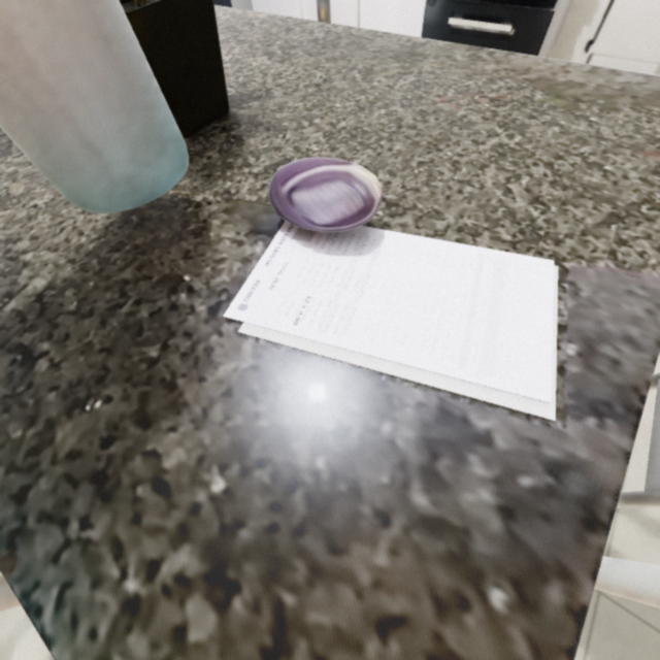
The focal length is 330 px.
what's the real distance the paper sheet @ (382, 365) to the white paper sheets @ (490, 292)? Looks like 3.9in.
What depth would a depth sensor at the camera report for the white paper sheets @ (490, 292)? Estimated at 9.3in.
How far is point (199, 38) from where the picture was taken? Around 13.4in.
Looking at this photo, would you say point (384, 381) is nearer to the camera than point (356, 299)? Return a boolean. True
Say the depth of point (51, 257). Roughly 11.5in.
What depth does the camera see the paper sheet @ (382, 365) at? About 8.4in.
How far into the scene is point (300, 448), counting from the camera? That's 7.5in.
